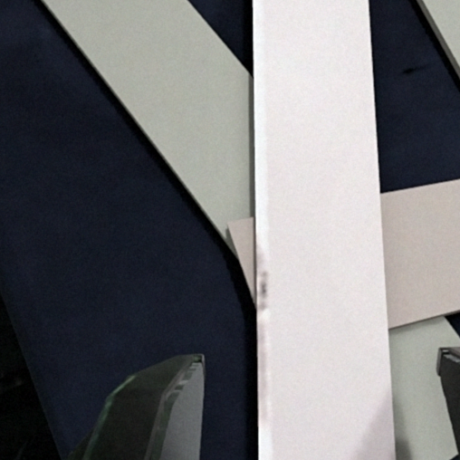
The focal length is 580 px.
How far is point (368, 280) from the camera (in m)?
0.128
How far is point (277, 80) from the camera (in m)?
0.142
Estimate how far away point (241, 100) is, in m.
0.147
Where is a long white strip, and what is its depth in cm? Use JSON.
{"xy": [334, 268], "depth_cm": 12.8}
